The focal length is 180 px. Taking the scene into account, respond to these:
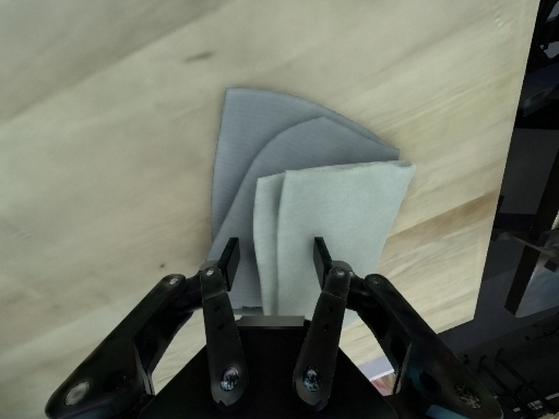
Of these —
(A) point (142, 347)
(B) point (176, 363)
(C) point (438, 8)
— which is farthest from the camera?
(B) point (176, 363)

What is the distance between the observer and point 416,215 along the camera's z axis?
0.222 meters

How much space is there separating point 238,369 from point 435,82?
9.40 inches

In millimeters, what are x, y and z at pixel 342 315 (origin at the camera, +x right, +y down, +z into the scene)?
(27, 45, 78)

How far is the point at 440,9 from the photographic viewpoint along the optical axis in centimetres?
13.4

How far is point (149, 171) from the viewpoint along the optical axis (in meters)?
0.153

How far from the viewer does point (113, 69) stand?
0.398ft

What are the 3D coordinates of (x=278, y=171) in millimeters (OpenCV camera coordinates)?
(0, -32, 153)

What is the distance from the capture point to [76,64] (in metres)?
0.118

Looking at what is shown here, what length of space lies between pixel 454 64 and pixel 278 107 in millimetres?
153

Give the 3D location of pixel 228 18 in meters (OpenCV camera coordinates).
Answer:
(-0.033, -0.125, 0.119)

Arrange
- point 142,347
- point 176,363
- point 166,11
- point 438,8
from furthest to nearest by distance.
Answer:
point 176,363, point 438,8, point 166,11, point 142,347

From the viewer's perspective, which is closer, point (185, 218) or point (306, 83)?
point (306, 83)

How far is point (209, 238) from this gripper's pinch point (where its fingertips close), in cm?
7.9

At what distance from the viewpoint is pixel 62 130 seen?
13.2 centimetres

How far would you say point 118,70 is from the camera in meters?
0.122

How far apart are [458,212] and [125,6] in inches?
14.27

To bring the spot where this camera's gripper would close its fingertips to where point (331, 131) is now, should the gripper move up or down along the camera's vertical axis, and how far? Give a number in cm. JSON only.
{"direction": "up", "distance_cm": 9.3}

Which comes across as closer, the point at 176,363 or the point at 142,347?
the point at 142,347

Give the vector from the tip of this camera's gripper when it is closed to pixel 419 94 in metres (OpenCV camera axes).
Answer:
(0.124, -0.129, 0.001)

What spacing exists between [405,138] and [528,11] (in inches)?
4.71

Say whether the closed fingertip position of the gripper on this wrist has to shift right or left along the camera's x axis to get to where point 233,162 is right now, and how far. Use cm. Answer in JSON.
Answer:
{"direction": "left", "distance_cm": 3.7}

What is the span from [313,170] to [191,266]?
17.2 cm

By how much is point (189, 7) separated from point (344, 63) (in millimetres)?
110

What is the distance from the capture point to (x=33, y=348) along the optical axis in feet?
0.729

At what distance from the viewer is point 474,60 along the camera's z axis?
154mm

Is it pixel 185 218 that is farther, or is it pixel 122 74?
pixel 185 218
